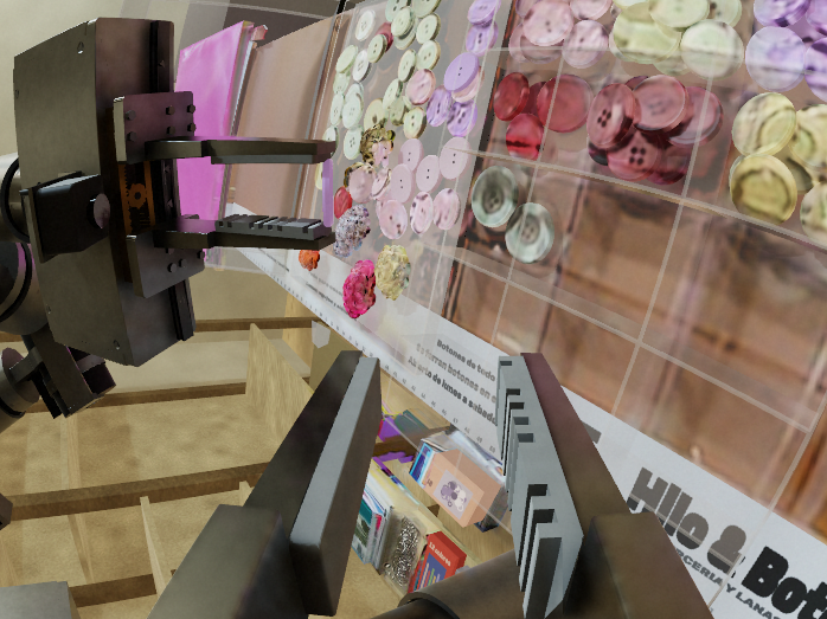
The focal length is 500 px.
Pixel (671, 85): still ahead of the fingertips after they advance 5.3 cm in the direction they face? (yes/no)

yes

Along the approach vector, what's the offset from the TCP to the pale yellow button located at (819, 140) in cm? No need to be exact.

around 6 cm

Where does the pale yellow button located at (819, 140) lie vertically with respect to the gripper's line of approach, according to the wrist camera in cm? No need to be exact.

up 5 cm

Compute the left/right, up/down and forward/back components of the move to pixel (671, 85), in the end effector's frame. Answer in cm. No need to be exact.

right 8 cm / up 7 cm / forward 10 cm

